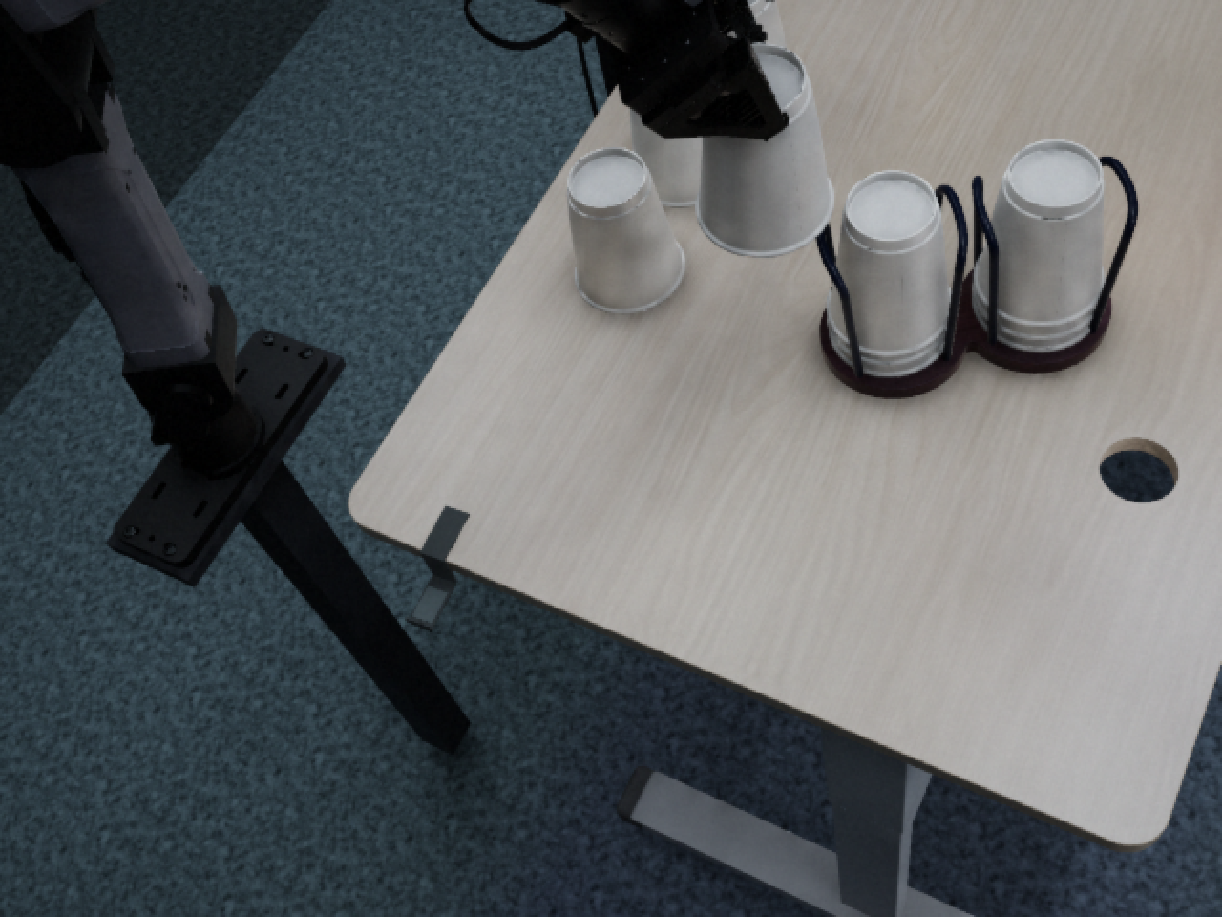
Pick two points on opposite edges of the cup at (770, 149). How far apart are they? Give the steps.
True span ≈ 12.8 cm
Endpoints: (758, 257), (783, 48)
Span in the image = √((783 - 758)² + (257 - 48)²) = 210 px
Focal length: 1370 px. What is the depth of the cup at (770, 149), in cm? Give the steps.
Depth = focal length · true span / span in the image = 1370 · 12.8 / 210 = 83.5 cm
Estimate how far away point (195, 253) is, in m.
2.067
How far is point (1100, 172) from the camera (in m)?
0.875
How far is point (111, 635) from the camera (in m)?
1.750
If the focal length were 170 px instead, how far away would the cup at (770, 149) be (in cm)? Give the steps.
Depth = focal length · true span / span in the image = 170 · 12.8 / 210 = 10.4 cm
